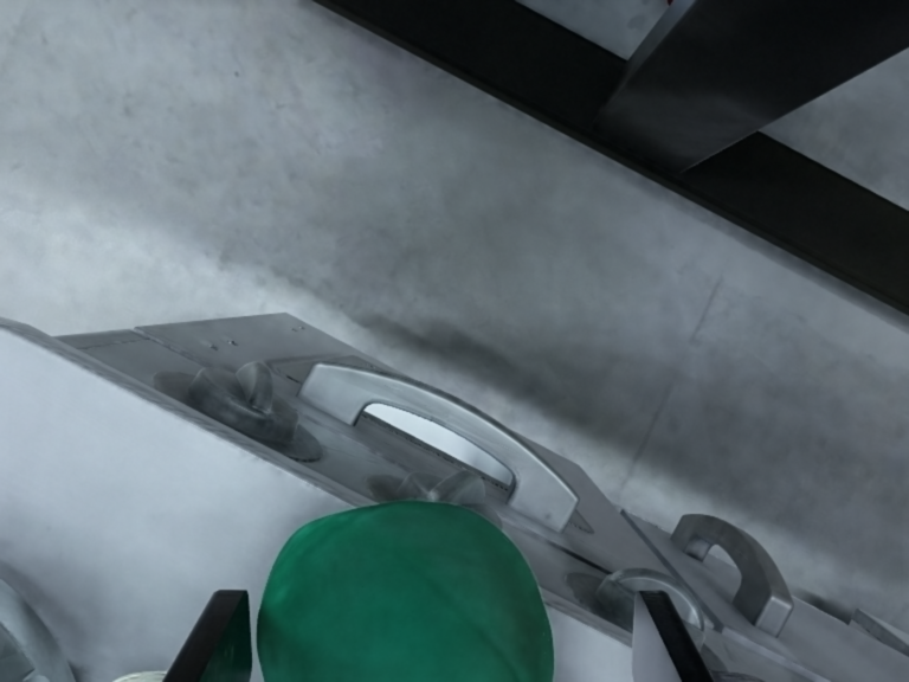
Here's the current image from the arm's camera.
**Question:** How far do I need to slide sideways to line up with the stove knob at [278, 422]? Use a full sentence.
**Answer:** I need to move sideways to line up with the stove knob at [278, 422], and the move is 0.051 m to the left.

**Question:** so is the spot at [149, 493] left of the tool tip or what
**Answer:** Yes

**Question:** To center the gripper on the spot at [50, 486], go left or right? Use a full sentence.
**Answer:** Compared with the jaws, the spot at [50, 486] is off to the left.

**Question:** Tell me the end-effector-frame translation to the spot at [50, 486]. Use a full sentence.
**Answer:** In the end effector's frame, the offset from the fingertips to the spot at [50, 486] is 0.102 m to the left, 0.019 m up and 0.022 m forward.

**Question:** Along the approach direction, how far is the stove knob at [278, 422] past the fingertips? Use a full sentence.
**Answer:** The along-axis distance from the fingertips to the stove knob at [278, 422] works out to 0.062 m.

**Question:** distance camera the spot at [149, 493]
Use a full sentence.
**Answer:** The spot at [149, 493] sits 0.207 m from the camera.

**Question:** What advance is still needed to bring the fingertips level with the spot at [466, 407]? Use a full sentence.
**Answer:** The remaining forward travel before the fingers are even with the spot at [466, 407] is 0.138 m.

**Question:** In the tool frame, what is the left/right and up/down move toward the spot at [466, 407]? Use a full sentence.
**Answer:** Lining the jaws up with the spot at [466, 407] requires a translation of 0.009 m to the right and 0.006 m up.

